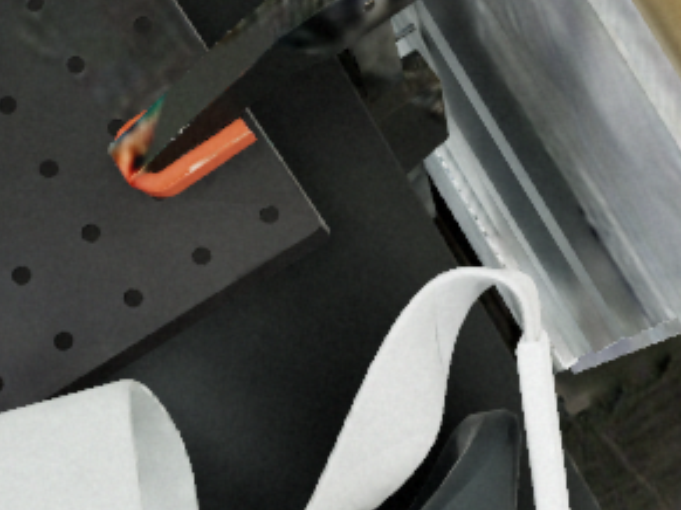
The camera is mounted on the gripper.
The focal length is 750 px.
Verify: the drawer at pixel <541, 12> has smaller depth from the camera than pixel <277, 380>. -> No.
How far is the drawer at pixel <541, 12> to pixel <579, 106>? Tell me briefly. -> Around 0.047 meters, point to point.
Judging from the image, how far is pixel <391, 218> from pixel <628, 377>? Tell me briefly. -> Approximately 0.875 meters.
If I'm looking through this camera, how far away is the clamp at pixel <284, 19>? Tell me briefly. -> It's about 0.232 meters away.
How far away from the viewer does pixel <391, 218> sit? Tell me briefly. -> Close to 0.258 meters.
need distance pixel <555, 448> to the clamp at pixel <284, 19>
Tell me briefly. -> Just about 0.145 meters.
Range to pixel <174, 190>? Tell me briefly. -> Looks like 0.253 meters.
